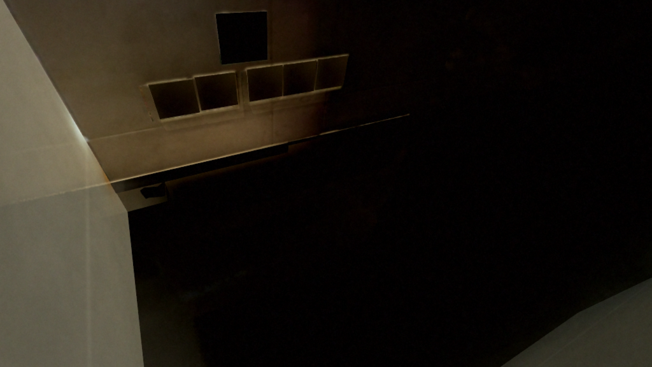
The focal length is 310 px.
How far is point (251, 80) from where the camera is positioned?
70.2 centimetres

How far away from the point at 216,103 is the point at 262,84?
11.3 centimetres

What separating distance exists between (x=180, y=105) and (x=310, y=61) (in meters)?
0.306

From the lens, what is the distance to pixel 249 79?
700mm

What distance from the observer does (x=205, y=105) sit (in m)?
0.697

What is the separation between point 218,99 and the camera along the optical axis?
700 mm

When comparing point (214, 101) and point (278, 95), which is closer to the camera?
point (214, 101)

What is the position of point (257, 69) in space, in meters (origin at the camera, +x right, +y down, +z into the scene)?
(-0.150, -0.251, 0.689)

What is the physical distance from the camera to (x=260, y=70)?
2.277 feet

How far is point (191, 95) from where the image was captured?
665 millimetres

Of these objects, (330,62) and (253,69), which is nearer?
(253,69)

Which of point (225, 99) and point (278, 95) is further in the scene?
point (278, 95)

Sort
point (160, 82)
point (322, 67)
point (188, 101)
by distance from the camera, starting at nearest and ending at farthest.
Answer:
point (160, 82) < point (188, 101) < point (322, 67)

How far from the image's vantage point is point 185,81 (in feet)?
2.092

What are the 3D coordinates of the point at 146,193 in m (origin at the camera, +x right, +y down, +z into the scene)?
(-0.460, 0.025, 0.805)

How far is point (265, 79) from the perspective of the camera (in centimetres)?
71.7

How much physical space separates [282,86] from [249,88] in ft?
0.265

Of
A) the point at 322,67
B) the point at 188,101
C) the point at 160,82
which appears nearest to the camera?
the point at 160,82

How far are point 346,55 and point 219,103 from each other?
1.067 ft

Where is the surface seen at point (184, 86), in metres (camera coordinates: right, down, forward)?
(-0.290, -0.198, 0.645)

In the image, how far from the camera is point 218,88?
26.79 inches

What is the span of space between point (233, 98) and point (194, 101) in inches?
3.35

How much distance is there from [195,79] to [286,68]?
199mm
